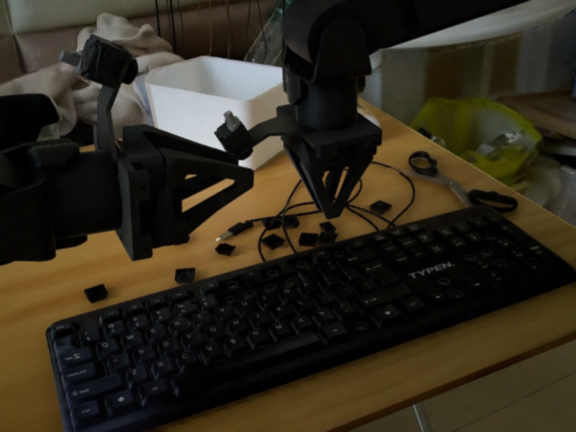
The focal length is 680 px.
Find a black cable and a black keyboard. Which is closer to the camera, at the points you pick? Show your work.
Black cable: at (393, 220), depth ≈ 68.4 cm
Black keyboard: at (100, 373), depth ≈ 49.1 cm
Depths: 49.1 < 68.4
Answer: black keyboard
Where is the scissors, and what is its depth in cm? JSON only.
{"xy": [474, 199], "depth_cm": 71.4}
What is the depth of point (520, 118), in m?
1.350
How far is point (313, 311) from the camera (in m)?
0.549
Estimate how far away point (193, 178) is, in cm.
52.4
